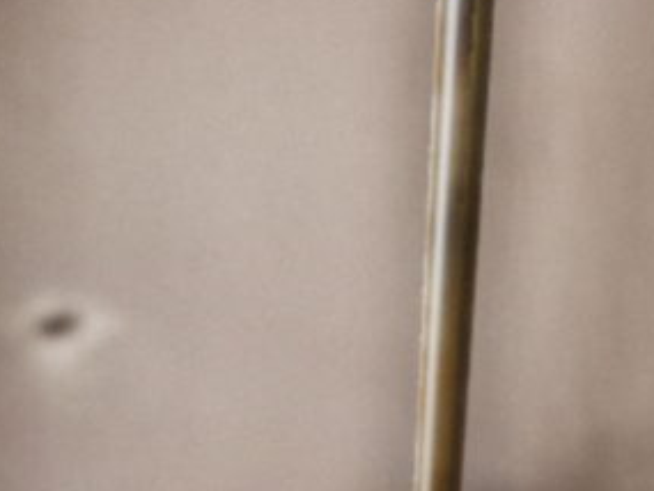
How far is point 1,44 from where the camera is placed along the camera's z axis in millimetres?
95

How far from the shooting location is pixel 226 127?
97 millimetres

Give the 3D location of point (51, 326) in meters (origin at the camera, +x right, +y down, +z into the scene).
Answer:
(-0.016, 0.005, 0.106)

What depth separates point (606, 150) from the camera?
0.097m

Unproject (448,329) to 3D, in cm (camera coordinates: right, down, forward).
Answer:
(0.6, 0.4, 9.4)

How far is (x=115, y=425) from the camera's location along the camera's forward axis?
10.9 cm

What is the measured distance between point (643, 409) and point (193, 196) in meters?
0.030

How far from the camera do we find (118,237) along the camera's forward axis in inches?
4.01

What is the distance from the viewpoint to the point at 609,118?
96 mm

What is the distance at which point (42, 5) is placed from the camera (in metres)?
0.094

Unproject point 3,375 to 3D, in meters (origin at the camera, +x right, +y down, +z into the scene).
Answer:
(-0.020, 0.008, 0.108)

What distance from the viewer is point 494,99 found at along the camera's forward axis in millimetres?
95

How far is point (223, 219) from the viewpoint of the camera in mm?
101
